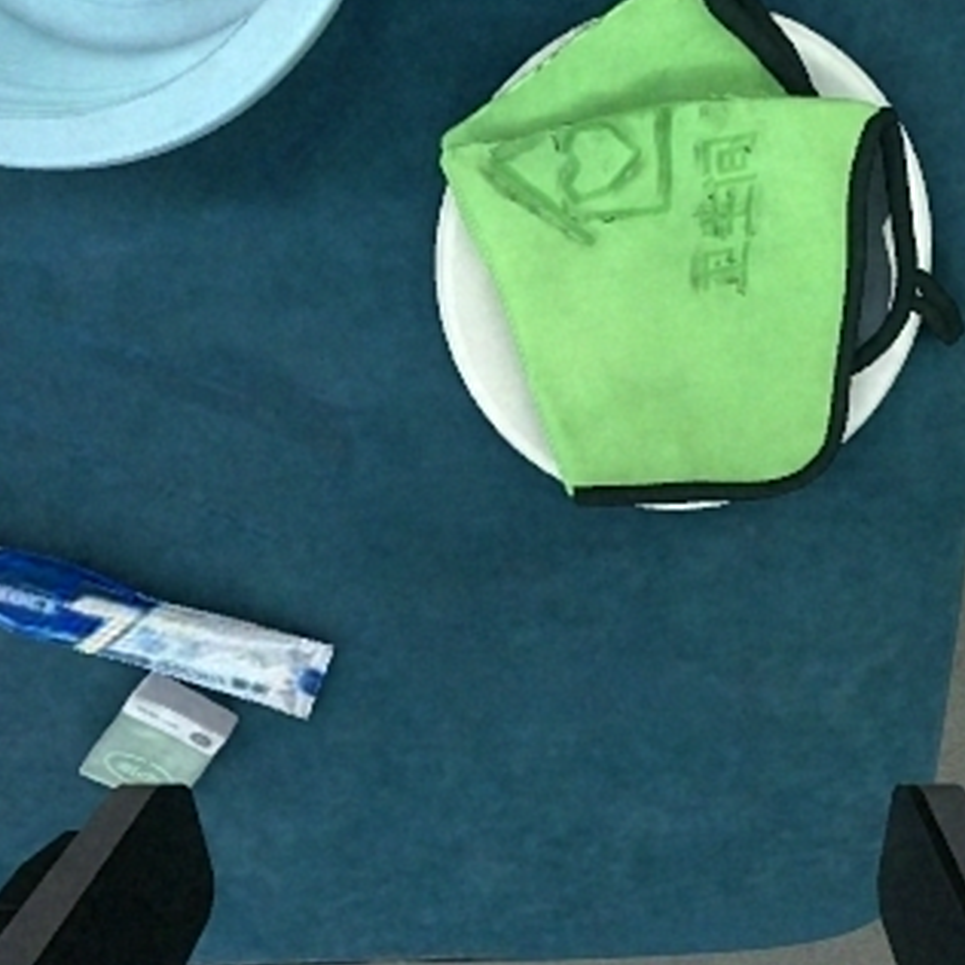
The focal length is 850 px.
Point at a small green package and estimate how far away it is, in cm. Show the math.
Pixel: (145, 743)
Edges: (118, 714), (201, 774)
Span in pixels = sqrt((201 - 118)**2 + (774 - 714)**2) = 102 px
True span ~ 5.5 cm
Distance from the camera = focal length * true span / span in pixels = 850 * 5.5 / 102 = 45.8 cm
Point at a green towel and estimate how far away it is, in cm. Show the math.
Pixel: (737, 239)
Edges: (617, 3), (802, 486)
Span in pixels = sqrt((802 - 617)**2 + (486 - 3)**2) = 517 px
True span ~ 20.3 cm
Distance from the camera = focal length * true span / span in pixels = 850 * 20.3 / 517 = 33.4 cm
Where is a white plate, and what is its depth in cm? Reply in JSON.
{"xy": [484, 334], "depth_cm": 36.8}
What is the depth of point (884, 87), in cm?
33.8
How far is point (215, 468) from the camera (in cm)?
41.4
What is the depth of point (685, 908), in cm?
54.7
